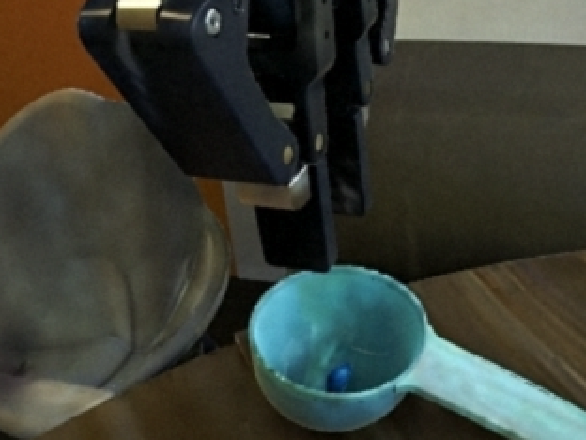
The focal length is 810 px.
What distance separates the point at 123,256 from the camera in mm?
1232

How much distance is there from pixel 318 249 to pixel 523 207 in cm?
105.9

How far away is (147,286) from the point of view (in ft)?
4.14

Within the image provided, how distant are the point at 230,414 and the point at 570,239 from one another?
103.3cm

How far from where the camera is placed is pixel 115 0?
0.546ft

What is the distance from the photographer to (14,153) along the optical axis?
123.2cm

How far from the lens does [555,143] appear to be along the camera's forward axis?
1172 mm

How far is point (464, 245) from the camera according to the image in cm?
130.3

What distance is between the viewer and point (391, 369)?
0.999 feet

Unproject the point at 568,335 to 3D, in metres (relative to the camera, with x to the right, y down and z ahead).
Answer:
(0.109, 0.046, 0.314)

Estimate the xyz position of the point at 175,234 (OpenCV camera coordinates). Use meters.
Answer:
(-0.173, 0.017, 1.312)

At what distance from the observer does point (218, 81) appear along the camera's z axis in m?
0.17

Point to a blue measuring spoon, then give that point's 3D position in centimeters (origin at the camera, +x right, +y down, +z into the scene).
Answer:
[361,331], at (2.7, 4.2, 31.8)

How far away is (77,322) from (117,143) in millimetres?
361
